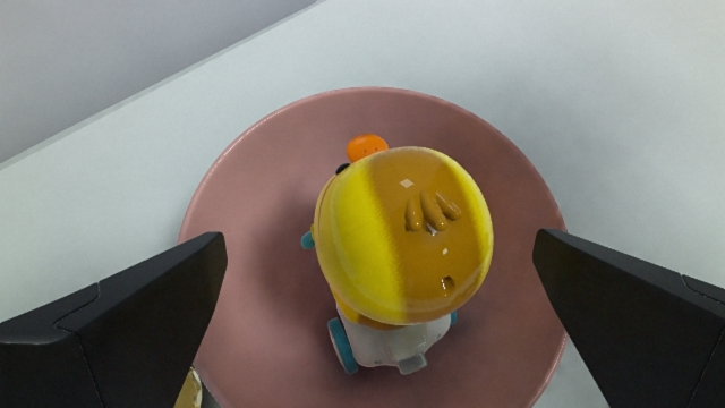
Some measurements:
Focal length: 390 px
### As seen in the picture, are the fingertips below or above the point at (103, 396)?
In the picture, the fingertips are above the point at (103, 396).

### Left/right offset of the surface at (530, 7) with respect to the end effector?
The left/right displacement of the surface at (530, 7) relative to the tool tip is 132 millimetres to the right.

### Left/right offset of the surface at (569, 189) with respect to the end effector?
The left/right displacement of the surface at (569, 189) relative to the tool tip is 126 millimetres to the right.

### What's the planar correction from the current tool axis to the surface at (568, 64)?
To center the surface at (568, 64) on the tool axis, the gripper moves 148 millimetres to the right and 35 millimetres up.

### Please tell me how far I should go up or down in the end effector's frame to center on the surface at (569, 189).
The up/down offset of the surface at (569, 189) from the tool axis, in the gripper's own frame, is 33 millimetres down.

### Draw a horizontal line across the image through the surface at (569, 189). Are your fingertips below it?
Yes.

